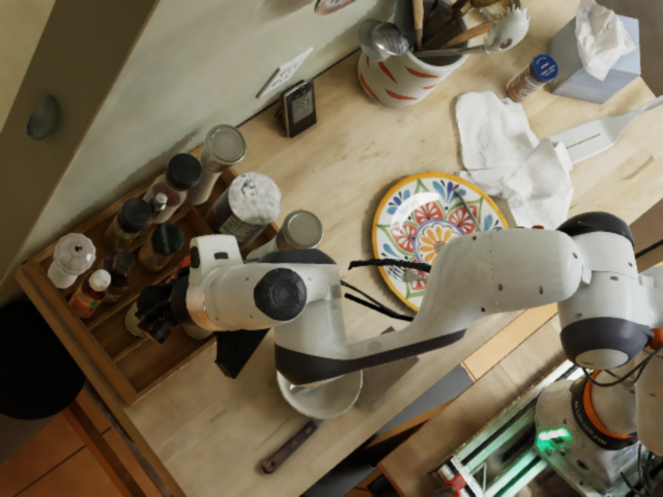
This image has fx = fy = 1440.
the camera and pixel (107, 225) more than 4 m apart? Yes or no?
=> No.
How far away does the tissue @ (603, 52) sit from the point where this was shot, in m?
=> 2.52 m from the camera.
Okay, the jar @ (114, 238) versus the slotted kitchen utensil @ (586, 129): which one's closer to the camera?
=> That would be the jar.
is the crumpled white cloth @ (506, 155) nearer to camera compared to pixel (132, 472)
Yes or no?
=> Yes.
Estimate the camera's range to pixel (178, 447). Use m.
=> It's about 2.18 m away.
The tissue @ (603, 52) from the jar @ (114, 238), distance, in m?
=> roughly 0.93 m
